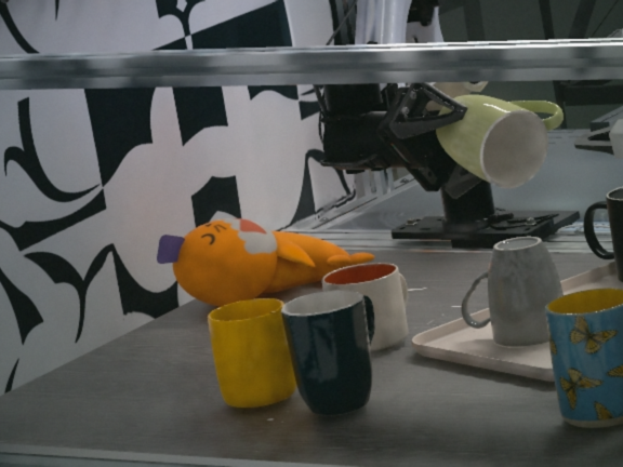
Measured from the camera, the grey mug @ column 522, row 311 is 3.1 metres away.
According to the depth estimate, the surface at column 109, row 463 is 3.0 metres from the camera.
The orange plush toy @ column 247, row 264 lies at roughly 3.4 metres from the camera.
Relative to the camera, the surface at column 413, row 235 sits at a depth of 3.6 metres.
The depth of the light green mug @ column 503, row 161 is 3.0 metres.
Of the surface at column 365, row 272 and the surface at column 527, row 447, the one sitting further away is the surface at column 365, row 272.
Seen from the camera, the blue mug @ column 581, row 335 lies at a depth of 2.8 metres.
